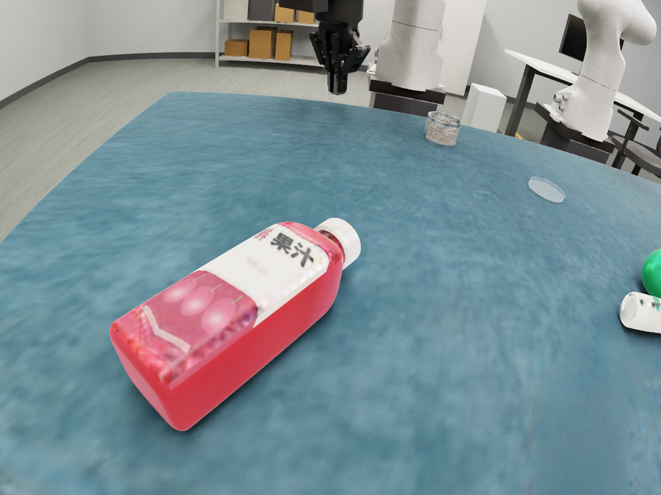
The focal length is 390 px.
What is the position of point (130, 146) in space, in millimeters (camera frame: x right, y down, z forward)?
(-277, -143, 474)

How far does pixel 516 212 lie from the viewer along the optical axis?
456mm

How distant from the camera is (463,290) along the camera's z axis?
329 mm

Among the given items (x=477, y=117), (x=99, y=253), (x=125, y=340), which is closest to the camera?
(x=125, y=340)

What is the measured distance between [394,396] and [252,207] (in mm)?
237

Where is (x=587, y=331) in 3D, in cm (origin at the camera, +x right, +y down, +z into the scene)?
(24.5, 7.8, 30.5)

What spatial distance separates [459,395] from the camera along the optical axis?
244 millimetres

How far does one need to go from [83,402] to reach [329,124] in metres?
0.520

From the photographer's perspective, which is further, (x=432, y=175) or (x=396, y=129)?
(x=396, y=129)

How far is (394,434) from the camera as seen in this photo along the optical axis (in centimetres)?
21.8

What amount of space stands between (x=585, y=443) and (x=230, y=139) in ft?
1.744

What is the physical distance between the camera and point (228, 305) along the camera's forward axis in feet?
0.668

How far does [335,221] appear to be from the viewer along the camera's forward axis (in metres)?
0.297

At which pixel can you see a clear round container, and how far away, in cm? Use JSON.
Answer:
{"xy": [440, 136], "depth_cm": 58.2}

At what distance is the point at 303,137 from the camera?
21.36 inches

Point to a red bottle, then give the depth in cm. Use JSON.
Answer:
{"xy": [175, 339], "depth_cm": 18.1}

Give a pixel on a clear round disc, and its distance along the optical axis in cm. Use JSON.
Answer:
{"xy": [540, 186], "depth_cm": 53.4}

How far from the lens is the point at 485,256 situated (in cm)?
37.3

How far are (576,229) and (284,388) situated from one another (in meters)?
0.438

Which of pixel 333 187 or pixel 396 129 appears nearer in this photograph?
pixel 333 187
